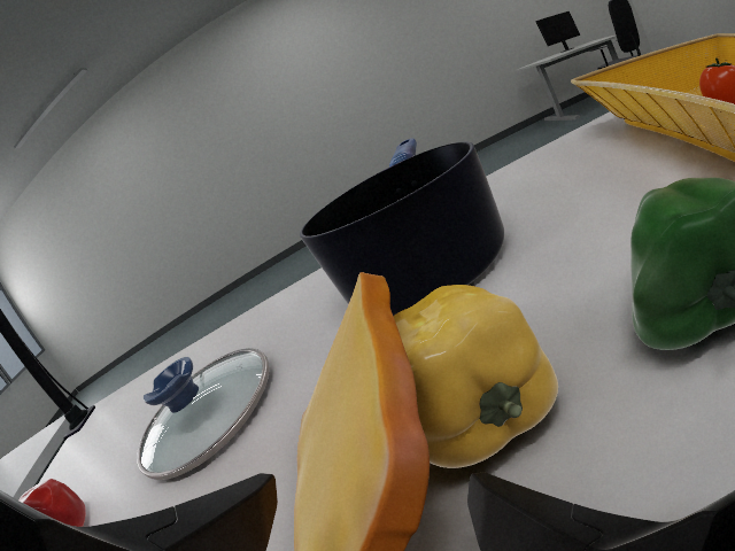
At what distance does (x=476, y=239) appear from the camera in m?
0.26

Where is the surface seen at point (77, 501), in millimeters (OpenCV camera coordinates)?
(-288, 224, 231)

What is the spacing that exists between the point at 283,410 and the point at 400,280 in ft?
0.43

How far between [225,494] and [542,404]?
117 mm

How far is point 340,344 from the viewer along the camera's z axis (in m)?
0.17

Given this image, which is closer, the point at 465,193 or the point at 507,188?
the point at 465,193

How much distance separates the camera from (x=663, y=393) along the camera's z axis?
115mm

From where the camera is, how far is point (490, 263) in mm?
276

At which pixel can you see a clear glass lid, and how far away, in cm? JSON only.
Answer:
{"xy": [165, 454], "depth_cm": 24.6}

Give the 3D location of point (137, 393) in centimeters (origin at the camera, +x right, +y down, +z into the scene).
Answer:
(-35.3, 18.1, 46.3)

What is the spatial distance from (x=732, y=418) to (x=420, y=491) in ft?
0.42

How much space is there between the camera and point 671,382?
0.12 metres

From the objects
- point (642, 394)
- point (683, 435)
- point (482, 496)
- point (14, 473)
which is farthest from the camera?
point (14, 473)

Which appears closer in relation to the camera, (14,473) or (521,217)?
(521,217)

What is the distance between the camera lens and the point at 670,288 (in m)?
0.11

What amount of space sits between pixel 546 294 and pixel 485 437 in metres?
0.13

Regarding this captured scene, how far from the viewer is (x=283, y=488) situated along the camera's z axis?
18.4 centimetres

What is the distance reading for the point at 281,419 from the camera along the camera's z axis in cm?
24.5
